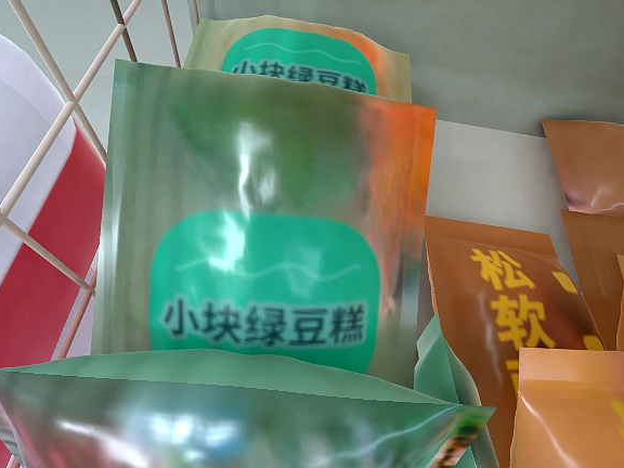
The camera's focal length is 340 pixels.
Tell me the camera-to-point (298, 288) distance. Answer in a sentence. In camera coordinates, point (298, 288) has a depth of 10.5 cm.
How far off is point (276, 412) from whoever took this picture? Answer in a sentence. The depth of point (276, 412) is 8.2 cm.
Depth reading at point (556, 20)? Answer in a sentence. The z-distance from the camera to point (556, 20) is 23.4 cm.
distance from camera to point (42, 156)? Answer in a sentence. Point (42, 156) is at a depth of 11.0 cm.
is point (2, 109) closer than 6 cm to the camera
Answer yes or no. no
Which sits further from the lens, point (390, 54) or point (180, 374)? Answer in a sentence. Checking point (180, 374) against point (390, 54), the farther from the camera turns out to be point (390, 54).
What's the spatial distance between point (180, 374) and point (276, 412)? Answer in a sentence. As the crow flies, point (180, 374) to point (276, 412) is 2.6 cm.
